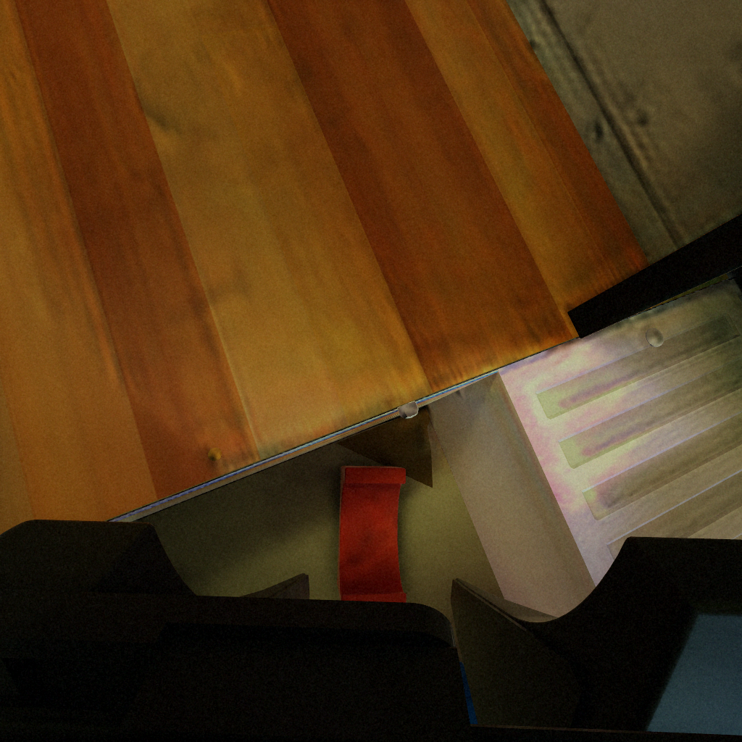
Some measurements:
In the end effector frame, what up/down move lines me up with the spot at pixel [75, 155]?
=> The tool-frame vertical offset from the gripper line to the spot at pixel [75, 155] comes out to 15.5 centimeters up.
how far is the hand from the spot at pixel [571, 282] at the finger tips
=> From the end effector fingertips to the spot at pixel [571, 282] it is 14.0 centimeters.
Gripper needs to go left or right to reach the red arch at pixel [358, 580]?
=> Relative to my fingers, the red arch is on my left.
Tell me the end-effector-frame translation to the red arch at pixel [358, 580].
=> In the gripper frame, the offset from the fingertips to the red arch at pixel [358, 580] is 1.0 centimeters left, 2.5 centimeters down and 2.3 centimeters forward.
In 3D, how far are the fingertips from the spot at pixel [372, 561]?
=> The spot at pixel [372, 561] lies roughly 3.9 centimeters from the fingertips.
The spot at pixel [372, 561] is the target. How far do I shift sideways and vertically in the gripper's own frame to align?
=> The in-plane displacement from the gripper axis to the spot at pixel [372, 561] amounts to 0.4 centimeters left and 2.3 centimeters down.
